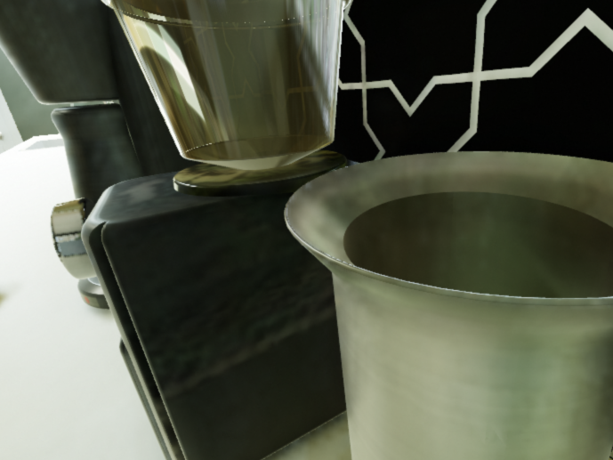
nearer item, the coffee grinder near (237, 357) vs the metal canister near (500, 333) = metal canister
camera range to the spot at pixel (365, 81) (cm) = 26.1
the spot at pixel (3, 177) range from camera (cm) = 138.2
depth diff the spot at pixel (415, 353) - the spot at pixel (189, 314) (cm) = -8.7
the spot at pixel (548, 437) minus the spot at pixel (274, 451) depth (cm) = -14.3
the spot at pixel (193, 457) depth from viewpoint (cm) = 19.9
